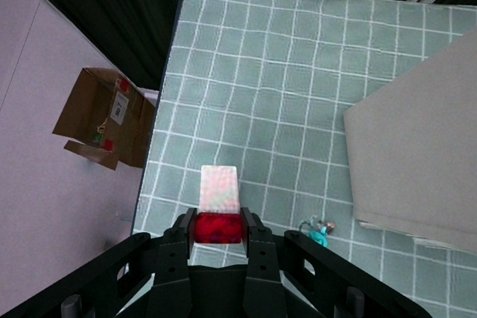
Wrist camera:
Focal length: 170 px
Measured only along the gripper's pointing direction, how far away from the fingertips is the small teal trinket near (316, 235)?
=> 0.054m
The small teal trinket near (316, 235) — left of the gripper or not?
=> no
